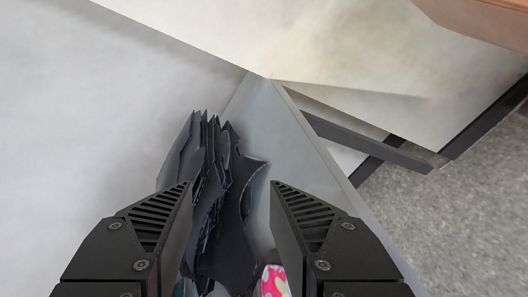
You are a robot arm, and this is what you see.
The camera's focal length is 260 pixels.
Query: Tell me the distance from the viewpoint to the black sheet at pixel <166, 177>.
Result: About 479 millimeters
Query: What is the forward (approach-axis) distance from the jaw tips to the spot at pixel <220, 213>?
Result: About 283 millimeters
Query: Depth estimate for the spot at pixel <467, 15>, please.
Result: About 304 millimeters
Query: How much do the fingers need to go left or right to get in line with the black sheet at pixel <166, 177>?
Result: 120 millimeters left
Query: The spot at pixel <220, 213>, relative to the gripper: left side or right side?
Result: Left
